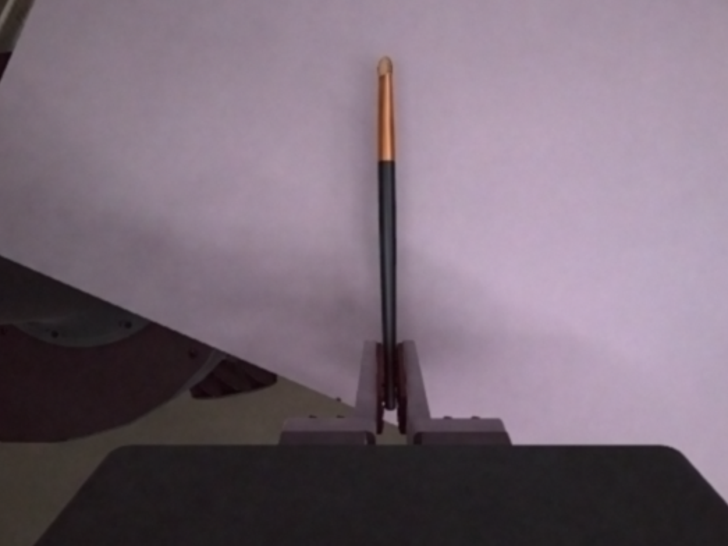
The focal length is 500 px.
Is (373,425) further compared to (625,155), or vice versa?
(625,155)

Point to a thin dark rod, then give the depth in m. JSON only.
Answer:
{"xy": [390, 234], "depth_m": 0.207}

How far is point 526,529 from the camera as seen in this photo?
0.100 metres

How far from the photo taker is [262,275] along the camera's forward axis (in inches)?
9.48

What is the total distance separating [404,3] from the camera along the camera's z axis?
0.791ft

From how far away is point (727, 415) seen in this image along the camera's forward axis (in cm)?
24.1

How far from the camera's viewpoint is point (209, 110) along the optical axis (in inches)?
9.48

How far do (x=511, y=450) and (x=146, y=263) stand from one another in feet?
0.618

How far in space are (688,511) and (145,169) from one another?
0.241m

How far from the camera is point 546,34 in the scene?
24.1 centimetres

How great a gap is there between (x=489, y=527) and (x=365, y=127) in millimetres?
187

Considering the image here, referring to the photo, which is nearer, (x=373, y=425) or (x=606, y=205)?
(x=373, y=425)

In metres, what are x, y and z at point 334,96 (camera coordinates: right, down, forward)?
(-0.013, -0.084, 0.241)

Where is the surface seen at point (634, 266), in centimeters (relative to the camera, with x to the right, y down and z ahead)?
(13.2, -0.3, 24.1)

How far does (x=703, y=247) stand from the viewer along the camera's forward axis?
0.241 m

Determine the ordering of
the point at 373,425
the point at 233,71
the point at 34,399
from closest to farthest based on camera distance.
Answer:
1. the point at 373,425
2. the point at 233,71
3. the point at 34,399

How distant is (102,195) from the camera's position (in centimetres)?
24.1

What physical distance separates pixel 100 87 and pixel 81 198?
0.053 metres
